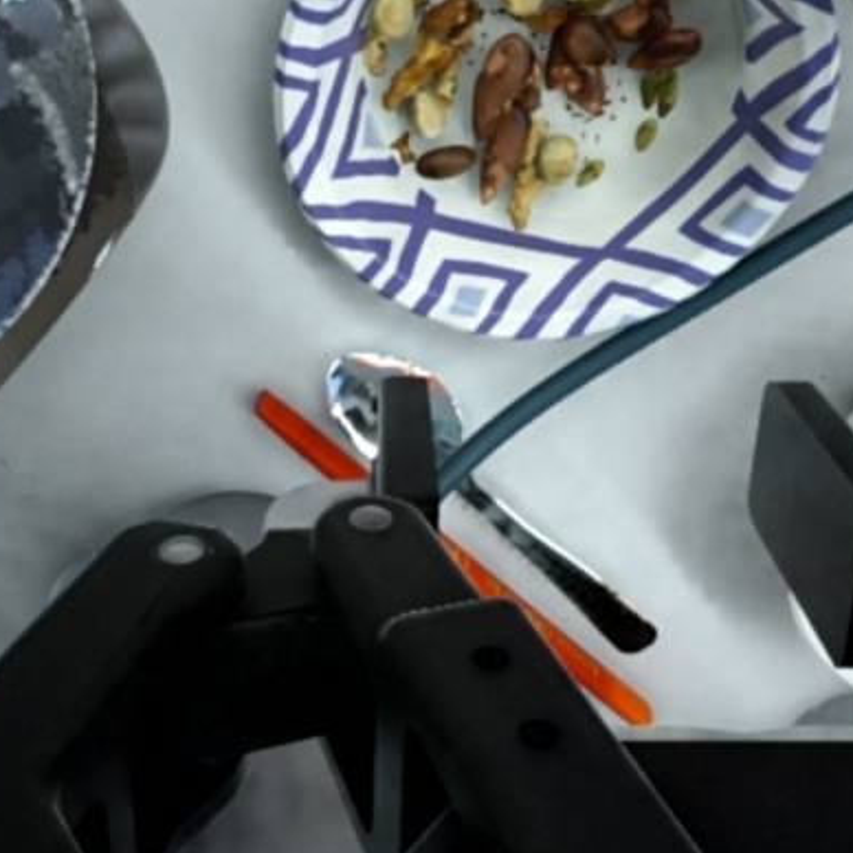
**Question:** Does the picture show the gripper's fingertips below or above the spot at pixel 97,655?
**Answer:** Above.

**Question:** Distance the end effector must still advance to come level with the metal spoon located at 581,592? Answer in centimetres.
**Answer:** 23.8 centimetres.

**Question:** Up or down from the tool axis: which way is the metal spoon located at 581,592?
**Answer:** Down.

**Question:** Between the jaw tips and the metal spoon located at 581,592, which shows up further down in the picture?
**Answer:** The metal spoon located at 581,592.

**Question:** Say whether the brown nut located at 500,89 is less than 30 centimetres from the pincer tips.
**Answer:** Yes.

